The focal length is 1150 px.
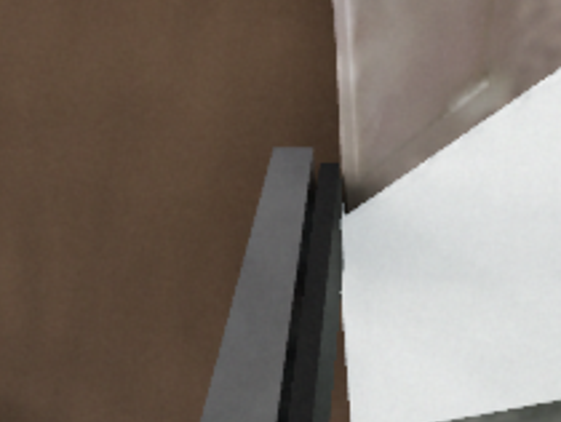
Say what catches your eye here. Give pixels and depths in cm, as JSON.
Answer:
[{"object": "flat blade", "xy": [490, 236], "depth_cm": 11.9}]

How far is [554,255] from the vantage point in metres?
0.120

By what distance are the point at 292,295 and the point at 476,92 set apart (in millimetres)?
26

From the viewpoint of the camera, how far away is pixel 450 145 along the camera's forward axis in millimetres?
112

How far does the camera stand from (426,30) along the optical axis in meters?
0.104

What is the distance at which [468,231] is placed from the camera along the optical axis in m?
0.119

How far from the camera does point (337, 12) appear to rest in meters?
0.104

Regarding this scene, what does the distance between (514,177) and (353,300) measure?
25 mm

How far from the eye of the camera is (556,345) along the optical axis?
0.425 ft

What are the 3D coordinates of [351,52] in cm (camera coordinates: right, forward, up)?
(0.6, 10.6, 1.5)

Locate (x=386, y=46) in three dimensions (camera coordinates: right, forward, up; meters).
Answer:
(0.010, 0.106, 0.015)

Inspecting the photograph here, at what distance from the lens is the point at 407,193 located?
11.7 cm

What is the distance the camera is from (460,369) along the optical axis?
0.439 ft

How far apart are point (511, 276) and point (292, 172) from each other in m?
0.027
